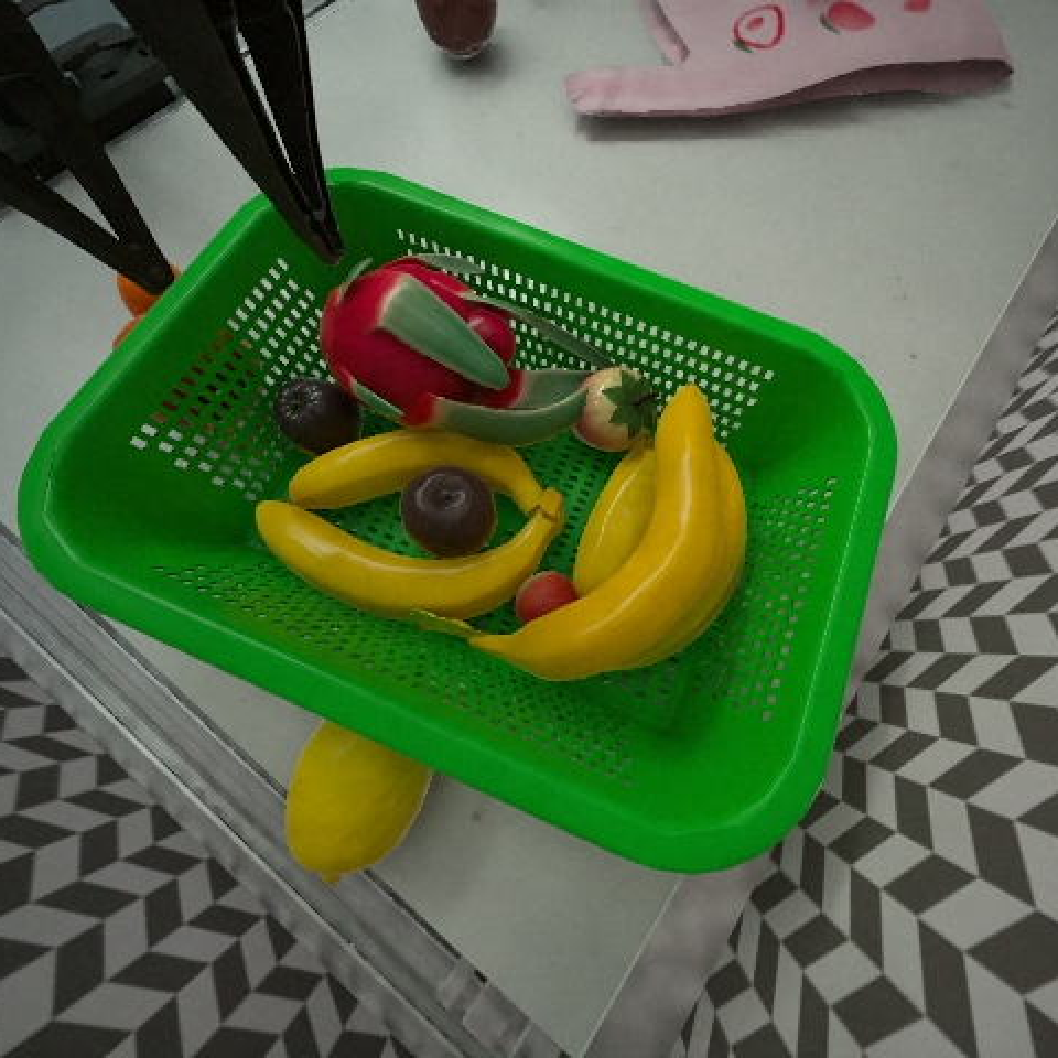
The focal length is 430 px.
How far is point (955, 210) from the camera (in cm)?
40.0
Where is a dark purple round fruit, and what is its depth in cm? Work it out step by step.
Position in the image: (441, 505)
Opposite edges: (401, 520), (493, 504)
Apparent size = sqrt((493 - 401)**2 + (520 - 504)**2) = 93 px
Physical size ~ 5.0 cm
Depth = focal length * physical size / apparent size = 430 * 5.0 / 93 = 23.1 cm
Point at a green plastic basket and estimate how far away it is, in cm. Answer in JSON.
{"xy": [679, 812], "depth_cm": 17.3}
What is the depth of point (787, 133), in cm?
41.7
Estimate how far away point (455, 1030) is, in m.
0.254
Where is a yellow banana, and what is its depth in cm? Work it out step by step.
Position in the image: (444, 585)
Opposite edges: (288, 490), (539, 557)
Apparent size = sqrt((539 - 288)**2 + (557 - 490)**2) = 260 px
Physical size ~ 15.8 cm
Depth = focal length * physical size / apparent size = 430 * 15.8 / 260 = 26.1 cm
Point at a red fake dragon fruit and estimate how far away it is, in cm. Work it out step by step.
Position in the image: (397, 360)
Opposite edges: (344, 282), (559, 434)
Apparent size = sqrt((559 - 344)**2 + (434 - 282)**2) = 263 px
Physical size ~ 14.1 cm
Depth = focal length * physical size / apparent size = 430 * 14.1 / 263 = 23.1 cm
